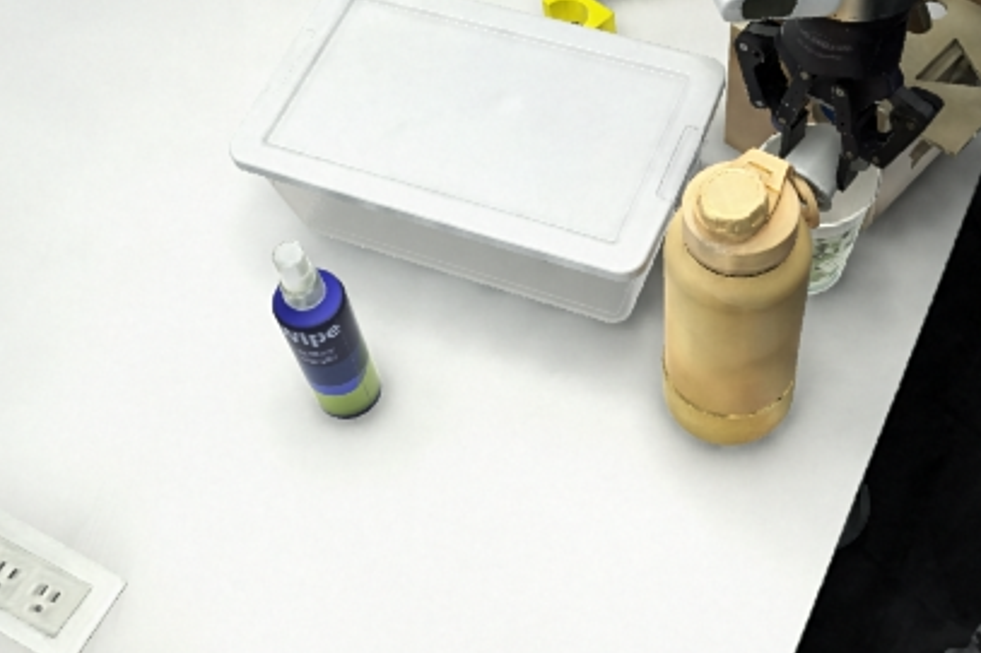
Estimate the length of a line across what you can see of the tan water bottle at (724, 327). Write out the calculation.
True span ≈ 8.7 cm
Opposite edges: (665, 324), (801, 332)
Span in pixels = √((801 − 665)² + (332 − 324)²) = 136 px
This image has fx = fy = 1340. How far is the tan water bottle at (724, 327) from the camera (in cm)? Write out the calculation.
Distance = focal length × true span / span in pixels = 1340 × 8.7 / 136 = 85.7 cm
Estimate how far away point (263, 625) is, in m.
0.94
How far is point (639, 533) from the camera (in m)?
0.94
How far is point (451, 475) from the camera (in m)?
0.98
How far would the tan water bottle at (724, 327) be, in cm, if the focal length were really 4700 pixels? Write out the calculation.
Distance = focal length × true span / span in pixels = 4700 × 8.7 / 136 = 300.7 cm
